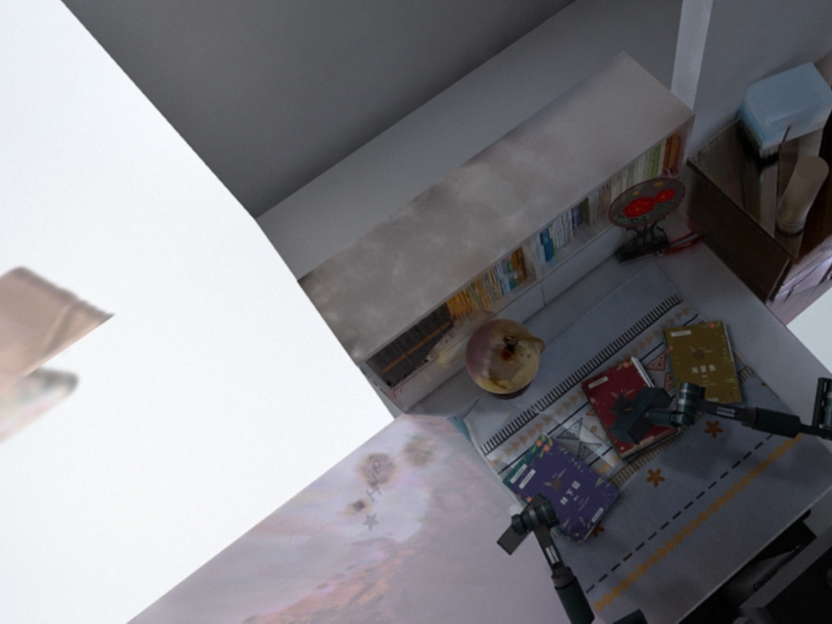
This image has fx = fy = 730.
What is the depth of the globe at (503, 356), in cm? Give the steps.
Real size ≈ 19.0 cm
Endpoints: (471, 335), (533, 376)
Size in the image = √((533 − 471)² + (376 − 335)²) = 74 px
Distance from the camera = focal length × real size ÷ size in the image = 730 × 19.0 ÷ 74 = 187.4 cm
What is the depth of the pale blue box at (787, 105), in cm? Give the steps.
Real size ≈ 18.1 cm
Endpoints: (776, 74), (799, 136)
Size in the image = √((799 − 776)² + (136 − 74)²) = 66 px
Distance from the camera = focal length × real size ÷ size in the image = 730 × 18.1 ÷ 66 = 200.2 cm
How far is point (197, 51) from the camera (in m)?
2.48
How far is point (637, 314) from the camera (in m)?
2.10
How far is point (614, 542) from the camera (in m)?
1.86
